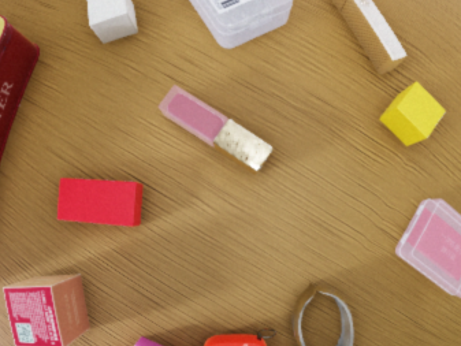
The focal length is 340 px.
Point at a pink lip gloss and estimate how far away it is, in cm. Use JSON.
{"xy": [181, 105], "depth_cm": 22.1}
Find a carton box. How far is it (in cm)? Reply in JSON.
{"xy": [59, 315], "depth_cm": 19.7}
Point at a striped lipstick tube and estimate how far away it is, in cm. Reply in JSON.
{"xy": [376, 28], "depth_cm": 21.4}
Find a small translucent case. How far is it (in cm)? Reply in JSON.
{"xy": [452, 244], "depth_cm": 21.4}
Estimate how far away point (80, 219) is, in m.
0.223
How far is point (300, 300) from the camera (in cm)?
22.9
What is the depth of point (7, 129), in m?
0.239
